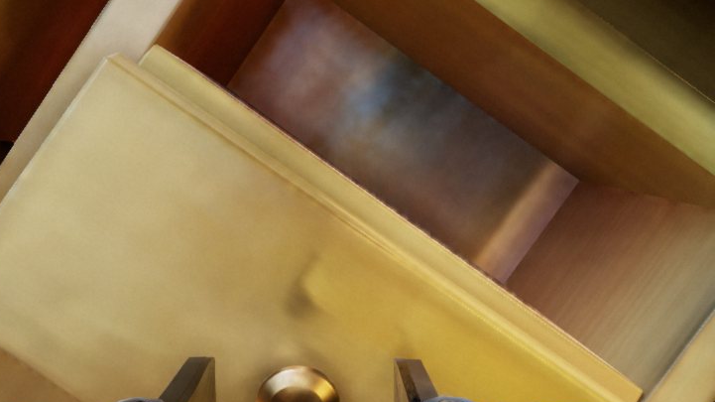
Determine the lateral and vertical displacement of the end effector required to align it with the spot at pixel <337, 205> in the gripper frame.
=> 8 mm to the right; 47 mm up.
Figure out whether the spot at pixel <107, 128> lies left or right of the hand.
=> Left.
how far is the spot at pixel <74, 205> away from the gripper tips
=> 82 mm.
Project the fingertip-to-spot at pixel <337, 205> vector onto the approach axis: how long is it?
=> 32 mm.
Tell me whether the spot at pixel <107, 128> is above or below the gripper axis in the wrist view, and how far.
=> 70 mm up.
